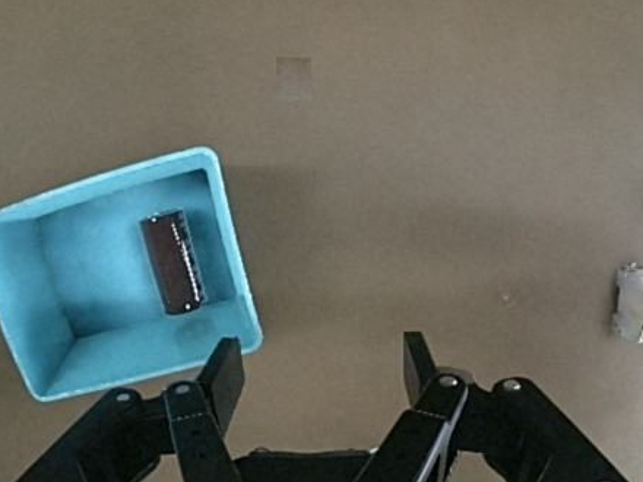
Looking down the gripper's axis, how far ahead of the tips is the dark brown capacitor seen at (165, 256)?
2.6 inches ahead.

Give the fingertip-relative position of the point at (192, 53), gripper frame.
It needs 3.5 inches to the left, 5.9 inches up and 4.1 inches forward.

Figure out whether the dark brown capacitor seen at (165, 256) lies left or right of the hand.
Left, as far as I can tell.

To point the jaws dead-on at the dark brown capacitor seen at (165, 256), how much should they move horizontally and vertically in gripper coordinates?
To line the gripper up with the dark brown capacitor seen at (165, 256) in its own frame, it should move 3.7 inches to the left and 1.0 inches up.

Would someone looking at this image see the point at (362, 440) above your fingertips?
No.

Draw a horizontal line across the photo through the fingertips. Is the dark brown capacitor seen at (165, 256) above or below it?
The dark brown capacitor seen at (165, 256) appears above the fingertips in the photo.

